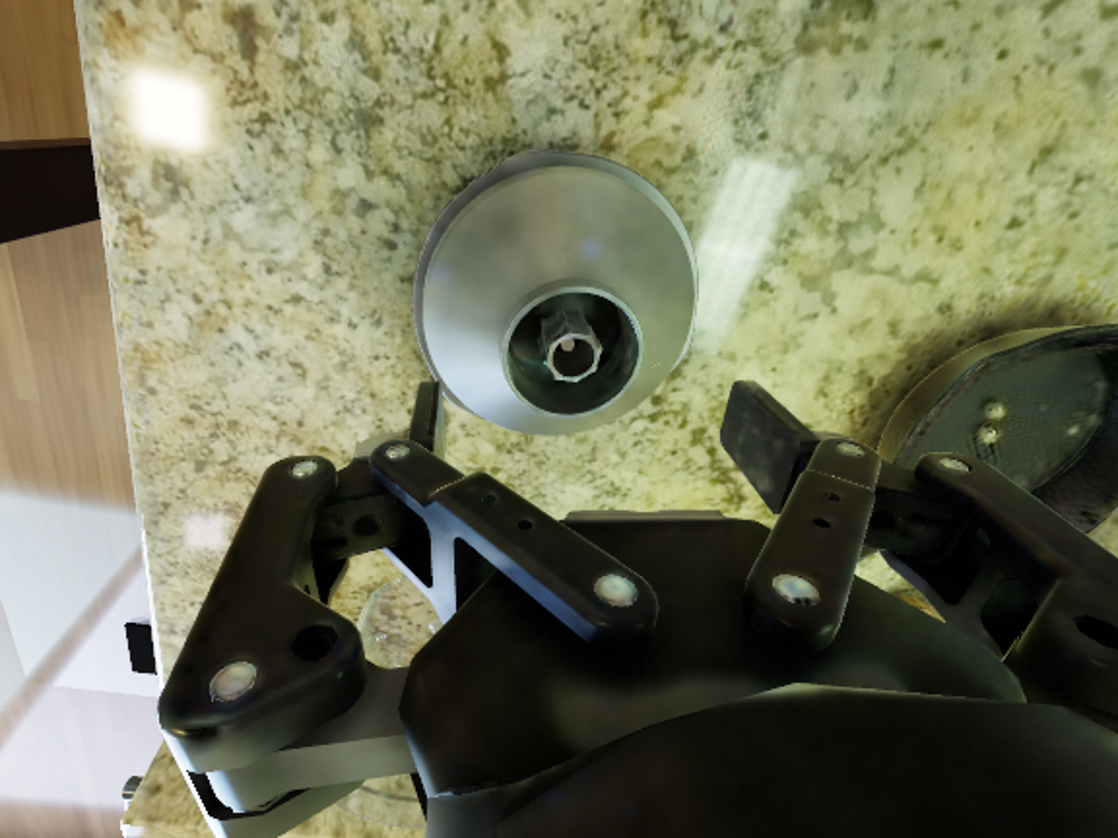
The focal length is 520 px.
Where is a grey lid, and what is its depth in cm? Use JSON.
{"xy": [577, 344], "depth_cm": 22.5}
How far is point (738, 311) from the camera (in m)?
0.28
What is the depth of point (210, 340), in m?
0.28
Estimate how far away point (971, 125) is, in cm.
24.2
